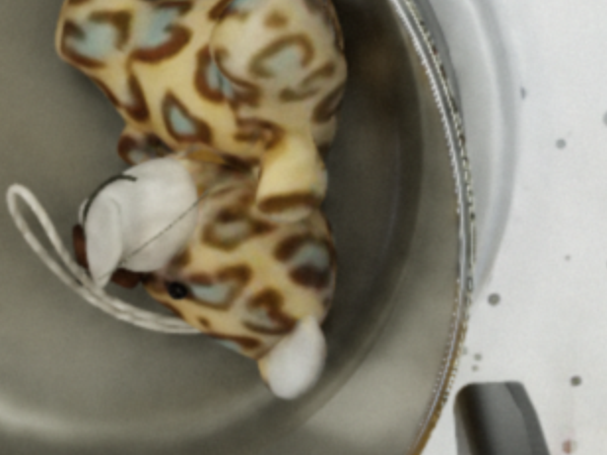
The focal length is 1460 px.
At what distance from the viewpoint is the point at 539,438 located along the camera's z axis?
14.8 centimetres

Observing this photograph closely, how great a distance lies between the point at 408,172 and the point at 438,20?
0.089ft

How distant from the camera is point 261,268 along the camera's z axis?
0.719 feet

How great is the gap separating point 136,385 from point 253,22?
0.290ft

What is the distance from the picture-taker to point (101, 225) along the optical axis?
218 mm

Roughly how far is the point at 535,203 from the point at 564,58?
2.7cm

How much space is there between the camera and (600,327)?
274 millimetres

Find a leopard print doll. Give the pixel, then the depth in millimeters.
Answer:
(225, 239), 217 millimeters

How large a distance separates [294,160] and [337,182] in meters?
0.037

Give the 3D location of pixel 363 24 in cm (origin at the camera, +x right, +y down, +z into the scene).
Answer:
(1.0, -3.3, 23.9)

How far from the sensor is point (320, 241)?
225 millimetres

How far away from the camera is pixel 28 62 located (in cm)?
24.7

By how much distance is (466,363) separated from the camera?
0.911ft

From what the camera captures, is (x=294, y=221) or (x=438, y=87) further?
(x=294, y=221)

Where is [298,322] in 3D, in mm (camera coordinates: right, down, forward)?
(-1, 15, 223)

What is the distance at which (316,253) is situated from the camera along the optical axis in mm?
222
